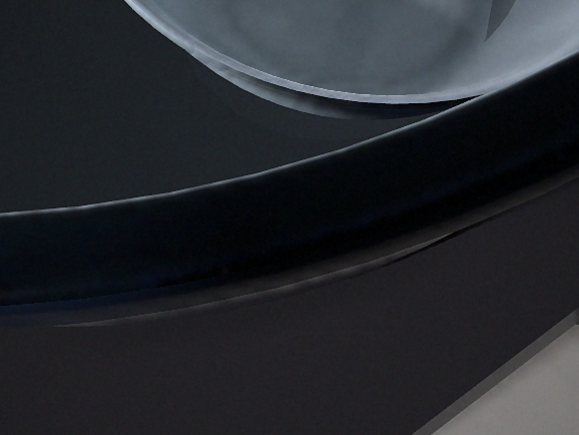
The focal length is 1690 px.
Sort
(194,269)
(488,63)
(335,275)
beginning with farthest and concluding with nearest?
1. (335,275)
2. (488,63)
3. (194,269)

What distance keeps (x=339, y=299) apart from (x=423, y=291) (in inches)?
1.02

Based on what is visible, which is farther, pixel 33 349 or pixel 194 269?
pixel 33 349

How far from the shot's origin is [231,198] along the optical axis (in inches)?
12.73

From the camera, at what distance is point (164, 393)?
20.19 inches

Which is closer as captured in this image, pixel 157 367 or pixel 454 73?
pixel 454 73

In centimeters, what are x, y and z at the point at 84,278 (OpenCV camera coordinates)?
(-3.9, 1.1, 32.0)

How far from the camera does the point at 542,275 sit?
0.519m

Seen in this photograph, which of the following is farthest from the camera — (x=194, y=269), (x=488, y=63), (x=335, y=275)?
(x=335, y=275)

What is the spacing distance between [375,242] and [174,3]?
10.0 cm

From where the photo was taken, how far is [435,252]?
0.522 m

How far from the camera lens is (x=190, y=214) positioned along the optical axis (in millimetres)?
323

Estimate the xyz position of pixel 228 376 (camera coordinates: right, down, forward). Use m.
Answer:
(-0.018, 0.048, 0.514)

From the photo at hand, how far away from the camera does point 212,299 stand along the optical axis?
33.0 centimetres

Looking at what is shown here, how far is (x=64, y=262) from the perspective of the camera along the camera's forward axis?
0.321 metres

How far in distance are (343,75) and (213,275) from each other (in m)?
0.099

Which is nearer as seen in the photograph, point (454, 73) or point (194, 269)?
point (194, 269)

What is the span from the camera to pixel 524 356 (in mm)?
530

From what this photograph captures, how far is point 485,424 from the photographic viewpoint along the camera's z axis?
3.933 feet

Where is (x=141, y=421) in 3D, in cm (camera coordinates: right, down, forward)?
(-4.5, 6.2, 51.1)

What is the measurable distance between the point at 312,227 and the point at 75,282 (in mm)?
46
